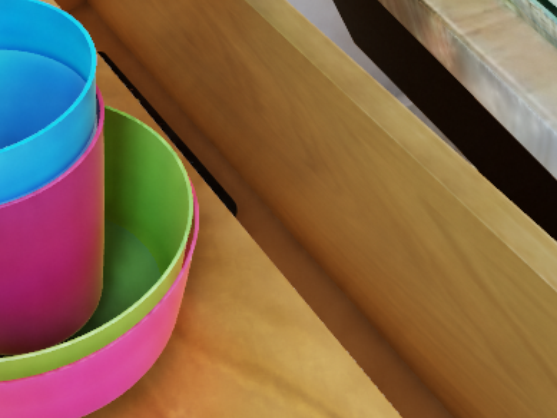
Is the spot at pixel (330, 156) nearer to the camera than the pinkish red bowl at (109, 381), or the other way round?
Answer:
pinkish red bowl at (109, 381)
Is the spot at pixel (371, 29) nearer to the camera than the spot at pixel (365, 102), or the other way round?
Answer:
spot at pixel (365, 102)
Is the spot at pixel (337, 378) nearer to the camera than the spot at pixel (436, 238), or the other way round?
Answer:
spot at pixel (337, 378)
Is the spot at pixel (367, 59) nearer to the camera than the spot at pixel (471, 297), or the other way round?
Answer:
spot at pixel (471, 297)
Estimate how far the pinkish red bowl at (109, 381) lies from the spot at pixel (371, 29) in the physical scene. Measure in mm.
Answer:
383
